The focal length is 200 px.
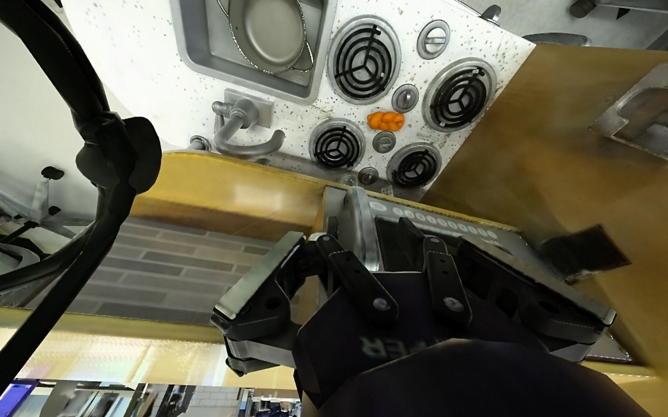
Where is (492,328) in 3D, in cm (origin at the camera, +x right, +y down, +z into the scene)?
(5.5, 4.1, 6.9)

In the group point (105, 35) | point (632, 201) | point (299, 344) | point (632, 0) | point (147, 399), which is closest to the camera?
point (299, 344)

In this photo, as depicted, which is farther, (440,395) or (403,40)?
(403,40)

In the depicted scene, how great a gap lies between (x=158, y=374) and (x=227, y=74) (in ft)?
1.474

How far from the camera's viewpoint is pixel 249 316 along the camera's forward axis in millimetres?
67

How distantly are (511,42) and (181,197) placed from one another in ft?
1.931

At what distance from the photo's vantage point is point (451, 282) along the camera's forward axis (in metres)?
0.080

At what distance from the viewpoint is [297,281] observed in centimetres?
11.7

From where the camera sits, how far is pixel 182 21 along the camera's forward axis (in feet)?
1.090

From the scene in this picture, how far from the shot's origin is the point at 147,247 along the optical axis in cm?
26.4

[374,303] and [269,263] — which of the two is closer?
[374,303]

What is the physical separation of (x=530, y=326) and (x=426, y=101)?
0.431 metres

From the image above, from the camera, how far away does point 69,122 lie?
98.9 centimetres

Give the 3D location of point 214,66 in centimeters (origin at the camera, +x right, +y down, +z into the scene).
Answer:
(-22.8, -27.4, 38.5)

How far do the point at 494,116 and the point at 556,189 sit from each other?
0.199m

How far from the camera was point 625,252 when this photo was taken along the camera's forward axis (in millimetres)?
212

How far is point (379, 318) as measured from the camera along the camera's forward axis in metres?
0.066
